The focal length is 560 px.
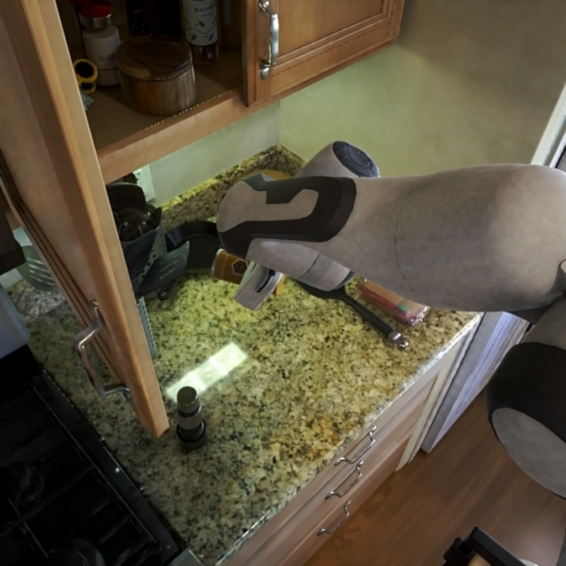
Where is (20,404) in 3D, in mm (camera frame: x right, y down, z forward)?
(-491, 227, 1043)

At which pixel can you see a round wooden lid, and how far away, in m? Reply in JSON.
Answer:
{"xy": [147, 52], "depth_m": 0.767}

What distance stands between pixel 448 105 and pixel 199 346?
2.184 feet

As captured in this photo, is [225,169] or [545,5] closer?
[545,5]

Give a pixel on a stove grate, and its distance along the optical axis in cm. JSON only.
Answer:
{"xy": [28, 440], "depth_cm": 94.9}

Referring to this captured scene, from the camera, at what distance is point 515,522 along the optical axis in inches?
71.57

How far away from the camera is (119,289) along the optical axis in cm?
33.8

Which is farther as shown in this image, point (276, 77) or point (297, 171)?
point (297, 171)

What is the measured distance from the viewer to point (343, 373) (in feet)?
3.65

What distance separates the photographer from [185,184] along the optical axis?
1299mm

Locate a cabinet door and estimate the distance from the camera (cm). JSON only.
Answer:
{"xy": [53, 163], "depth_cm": 26.8}

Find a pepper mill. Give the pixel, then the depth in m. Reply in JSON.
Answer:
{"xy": [195, 440], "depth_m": 0.972}

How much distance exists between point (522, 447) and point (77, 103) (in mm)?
289

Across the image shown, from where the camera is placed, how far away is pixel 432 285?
39.9 cm

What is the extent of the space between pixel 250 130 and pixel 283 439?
737mm

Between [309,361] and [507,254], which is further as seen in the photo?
[309,361]

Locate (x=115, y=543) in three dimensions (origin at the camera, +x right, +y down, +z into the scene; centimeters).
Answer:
(-26.6, 41.4, 88.9)

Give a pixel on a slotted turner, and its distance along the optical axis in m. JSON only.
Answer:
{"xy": [151, 284], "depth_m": 0.954}

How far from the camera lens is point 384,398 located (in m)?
1.08

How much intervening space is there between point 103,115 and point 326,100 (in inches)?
23.86

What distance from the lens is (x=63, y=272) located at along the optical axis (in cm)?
53.0

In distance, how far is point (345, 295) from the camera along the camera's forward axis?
1233mm
